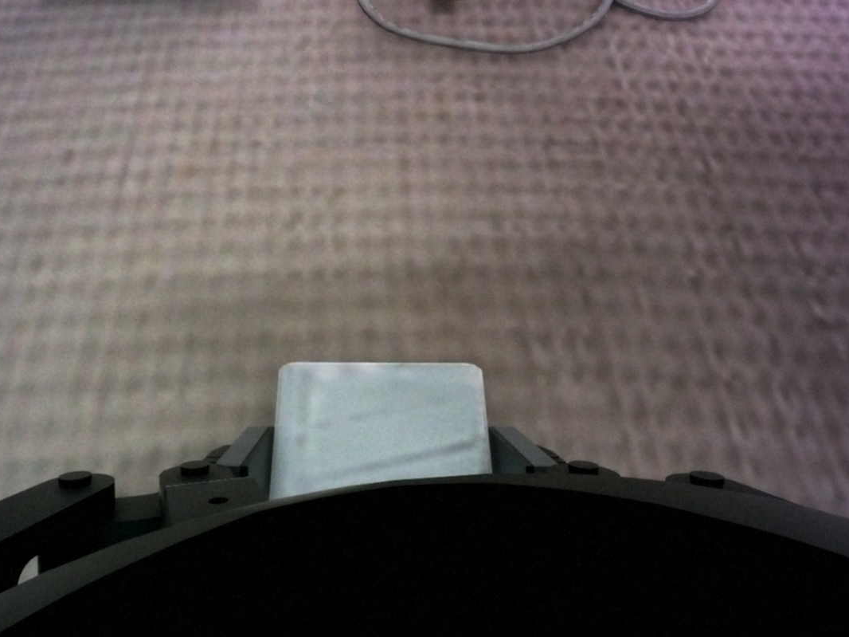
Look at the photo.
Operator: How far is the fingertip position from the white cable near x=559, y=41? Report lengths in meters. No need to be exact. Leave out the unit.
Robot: 0.20
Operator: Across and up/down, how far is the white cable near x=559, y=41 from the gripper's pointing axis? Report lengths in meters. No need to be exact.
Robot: right by 0.08 and up by 0.15
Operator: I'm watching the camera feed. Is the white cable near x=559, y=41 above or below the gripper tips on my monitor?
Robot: above
